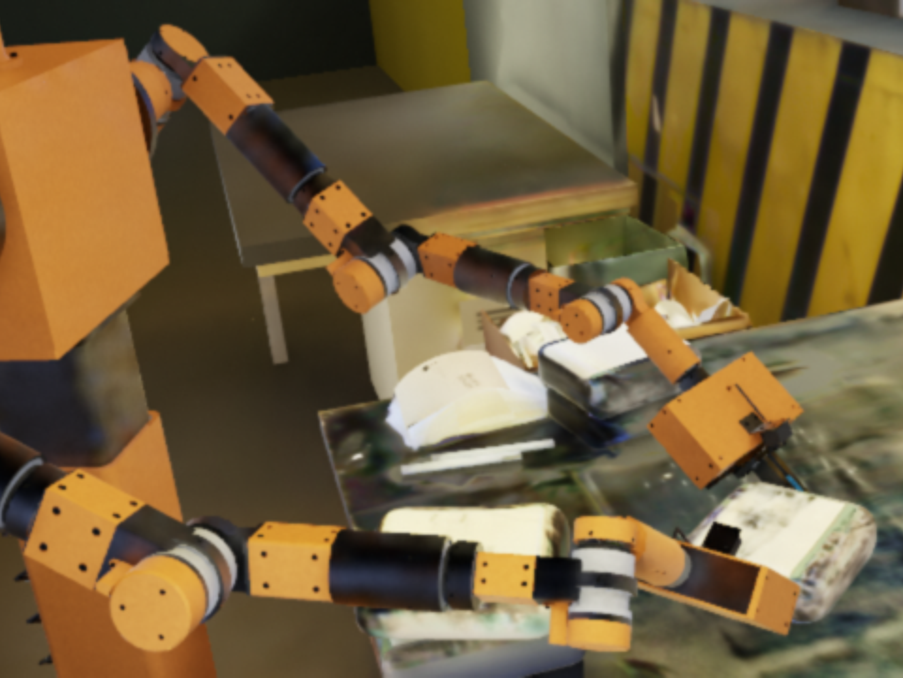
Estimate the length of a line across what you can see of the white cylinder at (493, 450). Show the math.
Actual size ≈ 15.6 cm
Edge pixels: (430, 459), (554, 442)
Size in the image = √((554 − 430)² + (459 − 442)²) = 125 px
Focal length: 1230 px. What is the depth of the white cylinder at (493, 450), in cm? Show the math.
Distance = focal length × actual size ÷ size in the image = 1230 × 15.6 ÷ 125 = 153.5 cm
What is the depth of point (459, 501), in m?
1.442
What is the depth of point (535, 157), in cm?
285.6
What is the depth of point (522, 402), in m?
1.597
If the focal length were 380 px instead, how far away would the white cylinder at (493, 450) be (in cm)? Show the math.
Distance = focal length × actual size ÷ size in the image = 380 × 15.6 ÷ 125 = 47.4 cm
